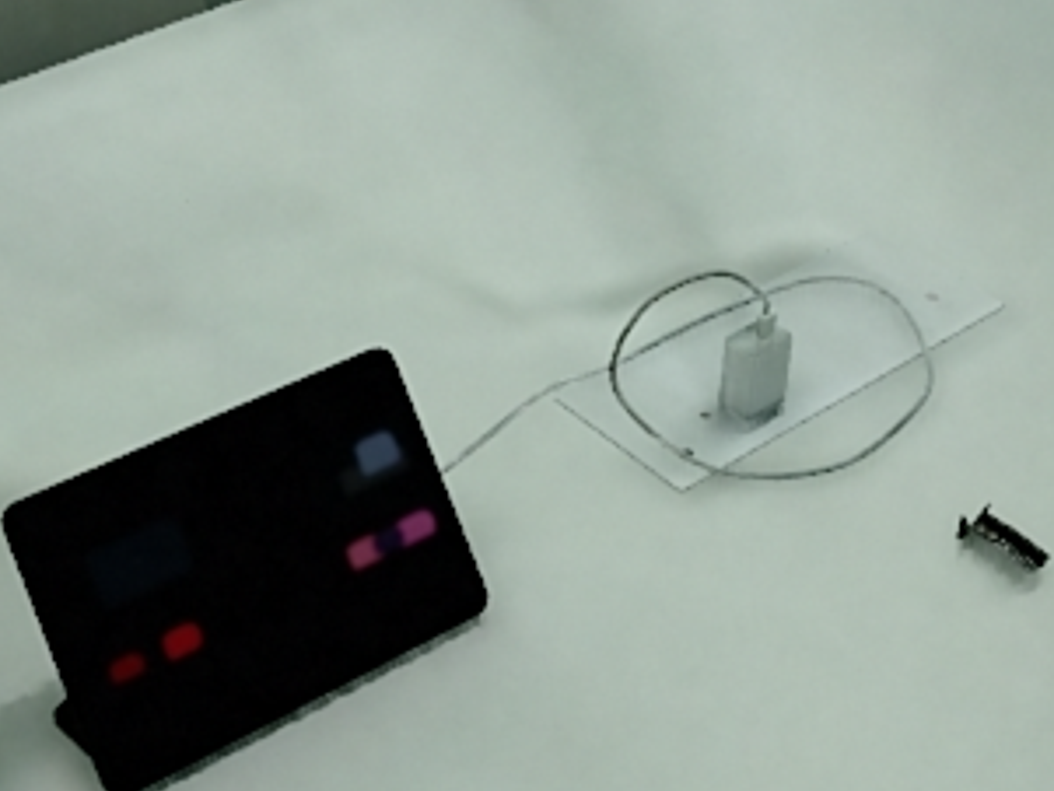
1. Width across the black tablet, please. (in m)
0.15 m
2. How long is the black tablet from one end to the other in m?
0.23 m
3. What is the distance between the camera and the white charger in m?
1.37 m
